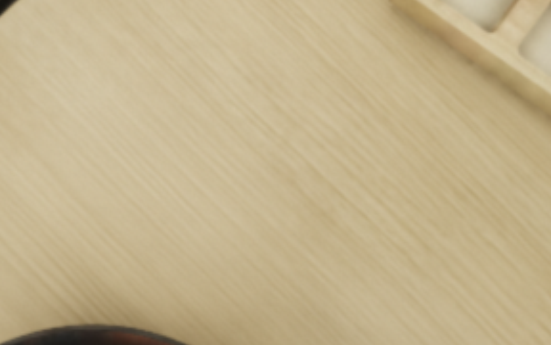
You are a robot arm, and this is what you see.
[request] What is the depth value of the spot at x=377, y=85? Use a full sentence.
[reply] The spot at x=377, y=85 lies at roughly 308 millimetres from the camera.
[request] Camera-to-spot at x=67, y=271 range? Use a full sentence.
[reply] In this image, the depth of the spot at x=67, y=271 is roughly 264 millimetres.
[request] Estimate, in the real 3D scene, the distance from the spot at x=92, y=252 to the spot at x=67, y=271. Use a full sentence.
[reply] Going straight from the spot at x=92, y=252 to the spot at x=67, y=271 covers 15 millimetres.
[request] How far into the scene is the spot at x=544, y=16, counting from the camera? Use a full sentence.
[reply] The distance between the lens and the spot at x=544, y=16 is 325 millimetres.
[request] Of the two, the spot at x=479, y=115 and the spot at x=79, y=236, which is closest to the camera? Use a full sentence.
[reply] Of the two, the spot at x=479, y=115 and the spot at x=79, y=236, the one nearest the camera is the spot at x=79, y=236.
[request] Could you estimate how far the spot at x=92, y=252 is from the camera? Use a full sentence.
[reply] Looking through the camera, the spot at x=92, y=252 is about 267 millimetres away.
[request] What's the 3D distance the spot at x=377, y=85 to the spot at x=544, y=16? Use a full sentence.
[reply] Taking depth into account, the spot at x=377, y=85 and the spot at x=544, y=16 are 90 millimetres apart.
